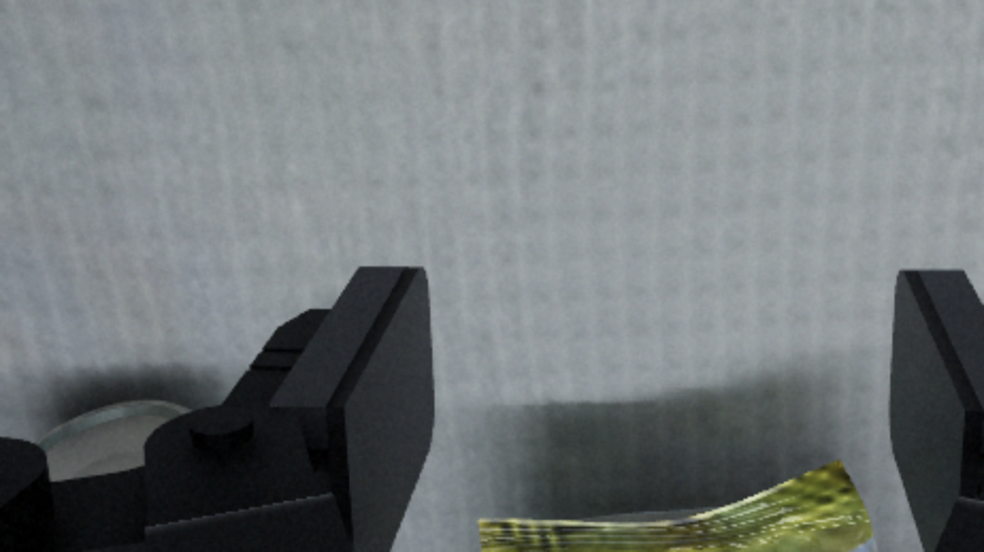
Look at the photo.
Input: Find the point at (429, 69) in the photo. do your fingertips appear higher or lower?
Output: lower
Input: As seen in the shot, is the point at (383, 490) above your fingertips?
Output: no
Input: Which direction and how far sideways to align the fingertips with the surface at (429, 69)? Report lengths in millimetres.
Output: left by 55 mm
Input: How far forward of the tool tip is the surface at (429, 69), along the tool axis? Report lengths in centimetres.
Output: 16.4 cm
